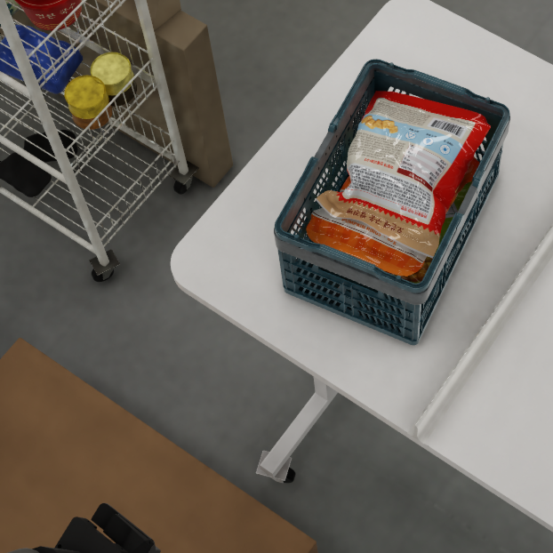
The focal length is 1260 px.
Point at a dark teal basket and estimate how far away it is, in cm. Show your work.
Location: (356, 296)
Opposite edges: (332, 312), (444, 80)
Apparent size = √((444 - 332)² + (312 - 80)²) = 258 px
Real size ≈ 33.8 cm
Depth = focal length × real size / apparent size = 1260 × 33.8 / 258 = 165.1 cm
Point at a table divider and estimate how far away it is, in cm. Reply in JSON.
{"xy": [476, 355], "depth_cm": 163.7}
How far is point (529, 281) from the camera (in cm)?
168.9
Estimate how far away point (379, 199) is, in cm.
160.5
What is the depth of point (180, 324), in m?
2.491
